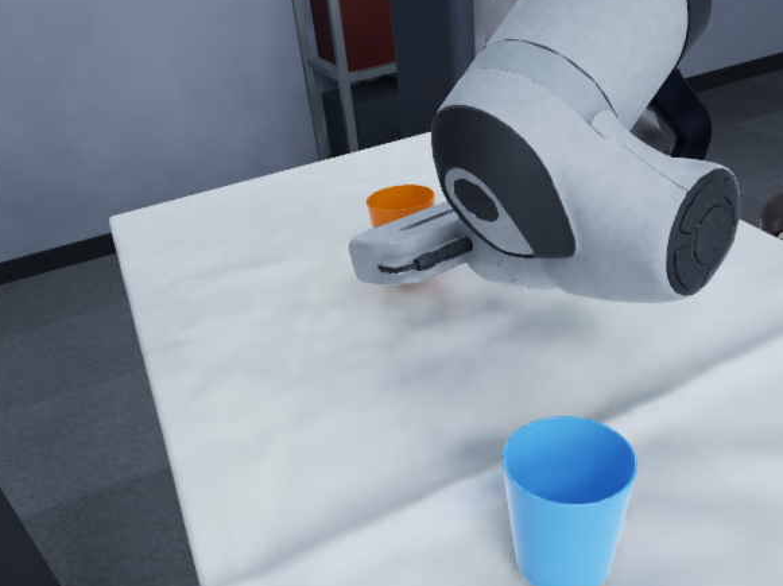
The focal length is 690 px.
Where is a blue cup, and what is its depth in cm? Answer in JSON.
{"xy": [578, 462], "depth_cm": 37.2}
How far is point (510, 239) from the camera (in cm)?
40.3
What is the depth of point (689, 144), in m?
1.141
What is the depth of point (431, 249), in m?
0.497
